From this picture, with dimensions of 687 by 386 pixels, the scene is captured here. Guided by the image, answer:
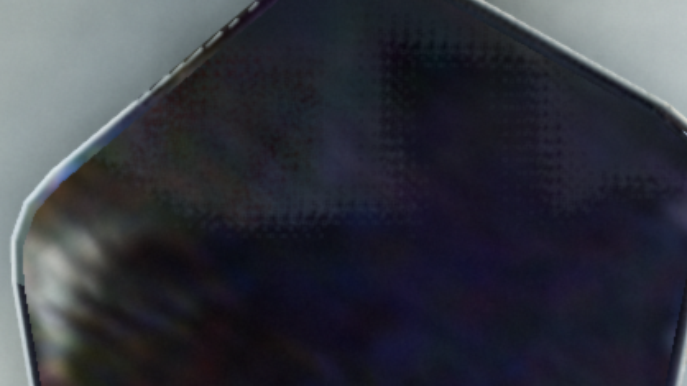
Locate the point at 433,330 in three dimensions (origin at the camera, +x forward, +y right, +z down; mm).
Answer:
(99, 6, 10)

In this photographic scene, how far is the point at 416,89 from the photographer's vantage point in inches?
3.86

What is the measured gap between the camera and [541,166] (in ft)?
0.32

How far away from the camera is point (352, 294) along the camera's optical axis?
100mm

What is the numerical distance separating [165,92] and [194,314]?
1.6 centimetres

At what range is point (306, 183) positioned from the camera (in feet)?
0.33

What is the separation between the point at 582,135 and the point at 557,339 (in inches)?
0.57

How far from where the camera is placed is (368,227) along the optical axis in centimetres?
9.9

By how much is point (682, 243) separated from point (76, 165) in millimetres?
43

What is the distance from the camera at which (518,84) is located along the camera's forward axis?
0.10 metres

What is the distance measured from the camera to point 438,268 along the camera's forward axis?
9.9cm

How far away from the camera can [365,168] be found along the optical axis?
0.10 meters

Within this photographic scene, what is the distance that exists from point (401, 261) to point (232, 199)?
1.3 centimetres

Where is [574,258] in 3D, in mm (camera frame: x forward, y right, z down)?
(98, 16, 5)

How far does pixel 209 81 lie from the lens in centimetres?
10.0

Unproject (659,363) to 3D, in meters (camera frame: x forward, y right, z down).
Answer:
(0.098, 0.022, 0.012)
